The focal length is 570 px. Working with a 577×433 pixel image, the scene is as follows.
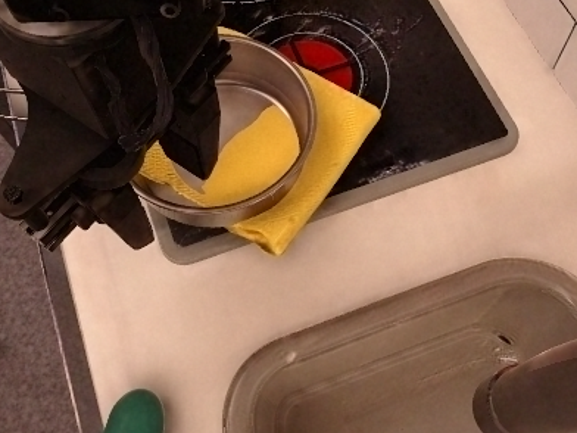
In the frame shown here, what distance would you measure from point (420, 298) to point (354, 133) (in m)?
0.09

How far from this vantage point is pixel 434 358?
31.7cm

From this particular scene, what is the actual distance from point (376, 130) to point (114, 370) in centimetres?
17.6

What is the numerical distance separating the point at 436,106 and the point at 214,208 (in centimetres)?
13.9

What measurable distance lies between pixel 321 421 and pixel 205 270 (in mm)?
106

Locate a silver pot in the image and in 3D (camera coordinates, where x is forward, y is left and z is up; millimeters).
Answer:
[264,68], at (294, 12, 74)

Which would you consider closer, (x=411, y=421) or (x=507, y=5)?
(x=411, y=421)

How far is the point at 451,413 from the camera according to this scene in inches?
11.97

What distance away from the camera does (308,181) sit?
28.2 cm

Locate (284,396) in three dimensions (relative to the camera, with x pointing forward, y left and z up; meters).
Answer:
(0.304, 0.002, -0.097)

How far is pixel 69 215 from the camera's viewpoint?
0.19 metres

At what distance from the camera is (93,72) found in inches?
6.14

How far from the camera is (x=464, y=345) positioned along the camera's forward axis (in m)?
0.32

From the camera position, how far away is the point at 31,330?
920 mm

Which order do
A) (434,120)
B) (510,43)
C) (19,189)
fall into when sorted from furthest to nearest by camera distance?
1. (510,43)
2. (434,120)
3. (19,189)

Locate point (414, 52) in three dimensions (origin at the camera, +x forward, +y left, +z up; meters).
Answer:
(0.326, -0.070, 0.091)

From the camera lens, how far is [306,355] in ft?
0.83

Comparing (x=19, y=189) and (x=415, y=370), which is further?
(x=415, y=370)
